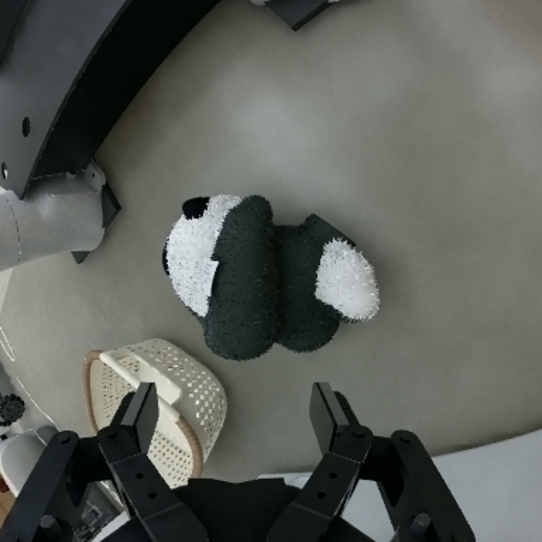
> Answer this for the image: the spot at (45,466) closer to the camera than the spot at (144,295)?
Yes
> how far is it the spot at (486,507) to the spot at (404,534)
roughly 24 centimetres
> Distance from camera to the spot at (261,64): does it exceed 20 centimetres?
Yes
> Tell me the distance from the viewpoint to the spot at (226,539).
Maybe 6 centimetres.
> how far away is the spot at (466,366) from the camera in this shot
It's 28 centimetres away.
